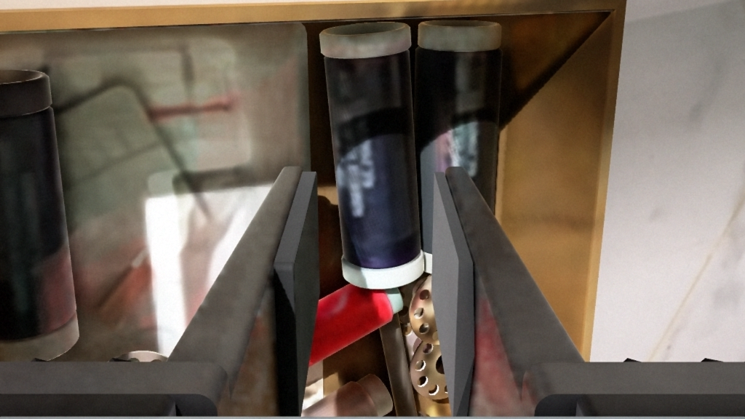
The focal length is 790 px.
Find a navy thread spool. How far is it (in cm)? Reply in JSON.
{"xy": [375, 212], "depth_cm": 17.2}
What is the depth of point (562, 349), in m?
0.089
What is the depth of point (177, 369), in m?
0.078
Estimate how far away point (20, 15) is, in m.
0.103
